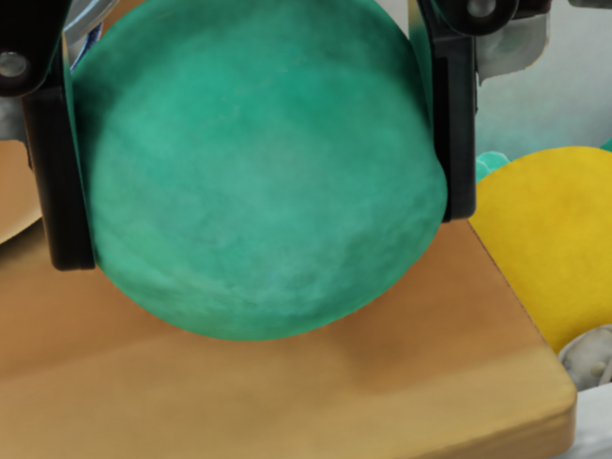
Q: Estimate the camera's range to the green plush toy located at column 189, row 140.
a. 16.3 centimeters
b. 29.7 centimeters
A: b
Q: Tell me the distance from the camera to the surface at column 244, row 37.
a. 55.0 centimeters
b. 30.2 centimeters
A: b
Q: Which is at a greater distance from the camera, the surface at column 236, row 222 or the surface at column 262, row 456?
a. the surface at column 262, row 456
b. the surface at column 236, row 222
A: a
